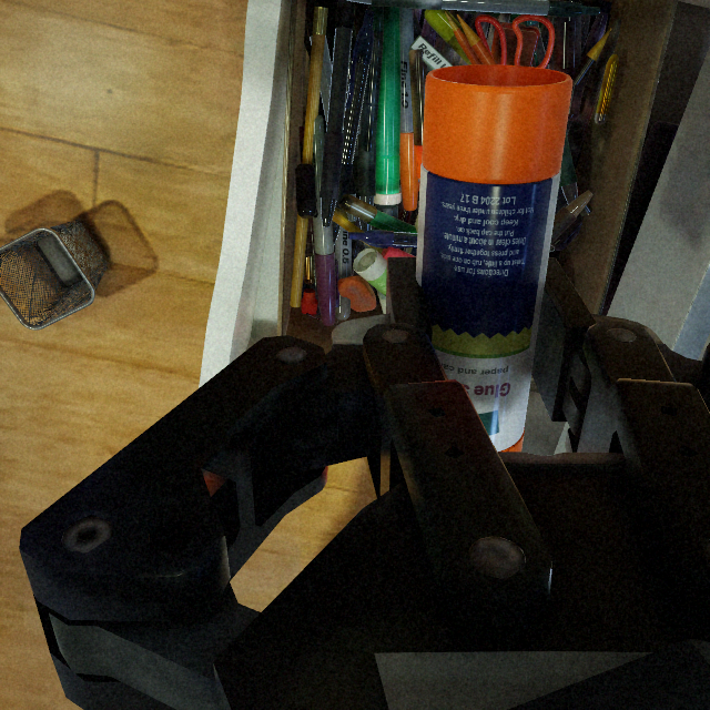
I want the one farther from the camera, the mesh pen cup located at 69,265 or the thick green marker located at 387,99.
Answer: Looks like the mesh pen cup.
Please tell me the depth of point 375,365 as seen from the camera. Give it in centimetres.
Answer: 11.8 centimetres.
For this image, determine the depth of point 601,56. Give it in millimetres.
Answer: I'd estimate 452 millimetres.
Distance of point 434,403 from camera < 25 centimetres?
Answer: Yes
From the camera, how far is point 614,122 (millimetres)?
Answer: Depth: 444 millimetres.
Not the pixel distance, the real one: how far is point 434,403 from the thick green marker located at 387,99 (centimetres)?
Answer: Roughly 38.2 centimetres in a straight line.
